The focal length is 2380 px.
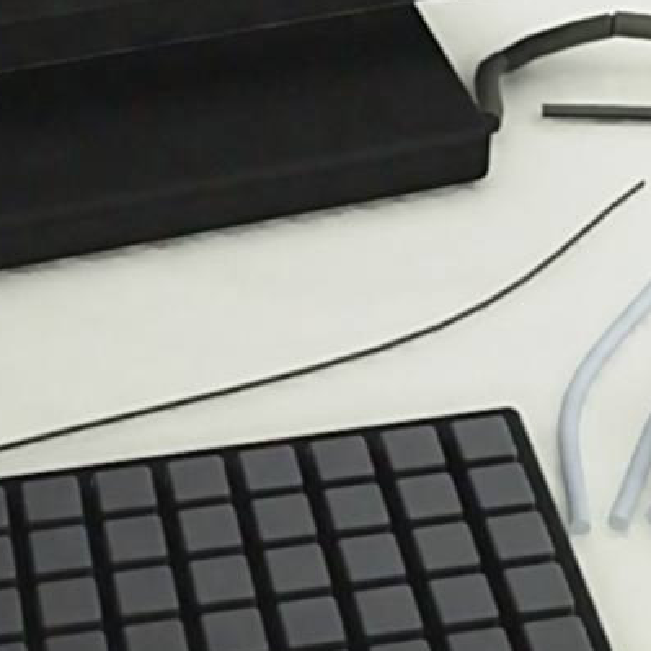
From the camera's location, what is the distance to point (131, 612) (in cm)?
57.9

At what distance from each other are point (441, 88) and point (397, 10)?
0.046 m

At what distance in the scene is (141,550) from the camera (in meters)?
0.594

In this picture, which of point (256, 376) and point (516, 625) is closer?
point (516, 625)

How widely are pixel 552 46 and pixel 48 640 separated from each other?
0.993ft

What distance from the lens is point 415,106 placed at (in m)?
0.739

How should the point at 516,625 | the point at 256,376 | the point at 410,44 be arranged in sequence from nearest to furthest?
the point at 516,625, the point at 256,376, the point at 410,44

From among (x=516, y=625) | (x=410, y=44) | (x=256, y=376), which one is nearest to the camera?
(x=516, y=625)

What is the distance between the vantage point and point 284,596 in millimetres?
586

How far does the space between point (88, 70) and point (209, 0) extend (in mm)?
65

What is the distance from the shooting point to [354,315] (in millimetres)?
699

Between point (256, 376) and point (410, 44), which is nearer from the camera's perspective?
point (256, 376)

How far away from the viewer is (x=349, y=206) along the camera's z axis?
738mm

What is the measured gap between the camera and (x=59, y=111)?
29.02 inches

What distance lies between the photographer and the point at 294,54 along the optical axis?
761 millimetres

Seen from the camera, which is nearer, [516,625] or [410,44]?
[516,625]

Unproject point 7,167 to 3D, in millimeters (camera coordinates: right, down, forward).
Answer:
(-96, -48, 716)

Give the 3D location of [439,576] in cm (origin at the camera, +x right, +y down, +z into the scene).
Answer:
(2.8, 6.2, 59.2)

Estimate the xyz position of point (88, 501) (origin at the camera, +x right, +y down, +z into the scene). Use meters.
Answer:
(-0.062, 0.046, 0.618)

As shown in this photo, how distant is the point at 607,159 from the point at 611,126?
1.8 centimetres

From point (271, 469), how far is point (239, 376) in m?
0.068

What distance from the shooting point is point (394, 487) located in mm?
614

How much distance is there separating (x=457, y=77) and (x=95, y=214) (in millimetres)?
128
